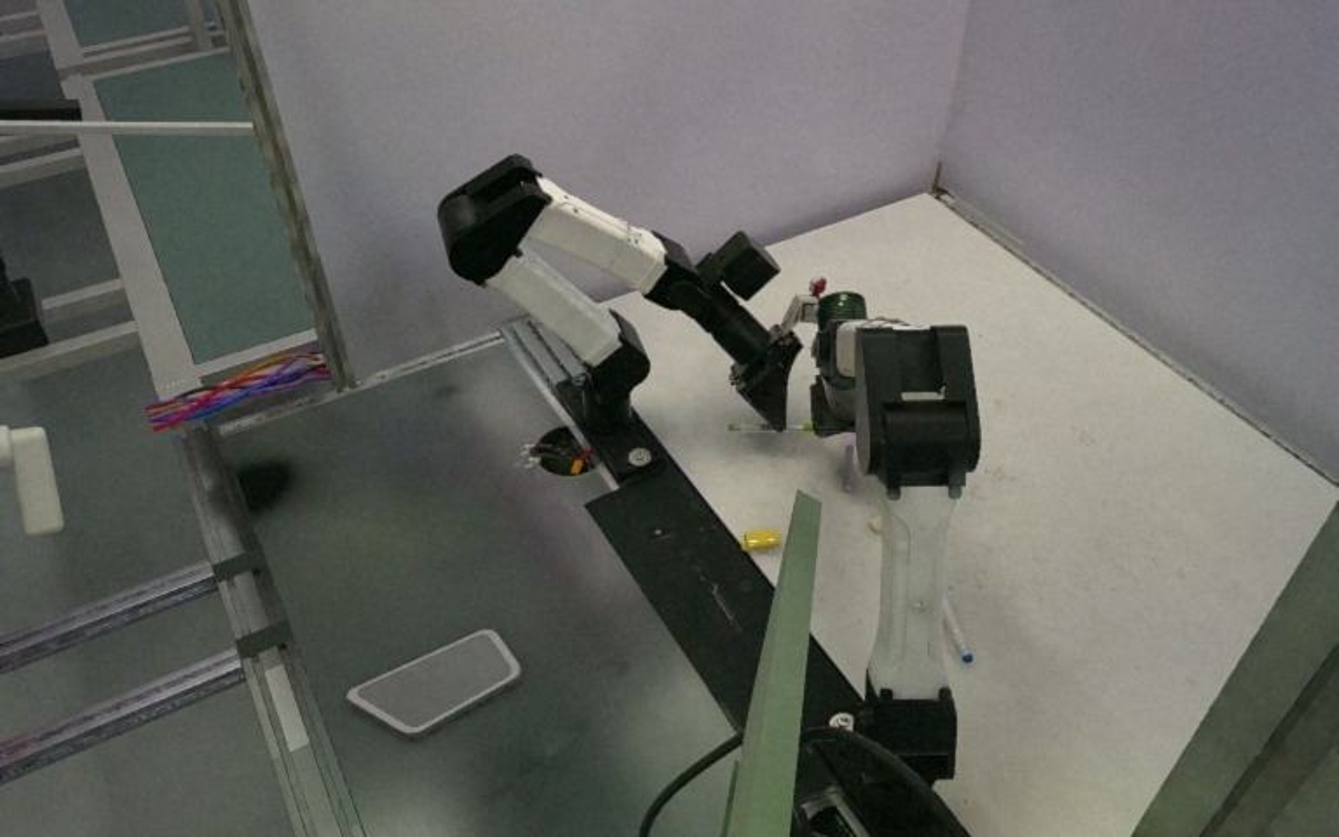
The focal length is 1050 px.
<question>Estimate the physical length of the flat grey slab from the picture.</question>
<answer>157 millimetres.</answer>
